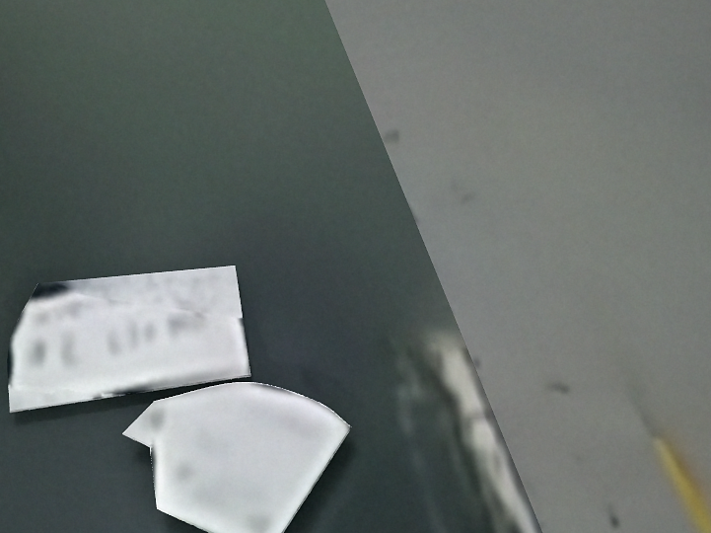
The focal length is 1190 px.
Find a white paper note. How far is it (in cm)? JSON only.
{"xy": [127, 346], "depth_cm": 31.6}
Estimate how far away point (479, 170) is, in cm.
168.4
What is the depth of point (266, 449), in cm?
28.9
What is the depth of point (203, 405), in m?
0.30
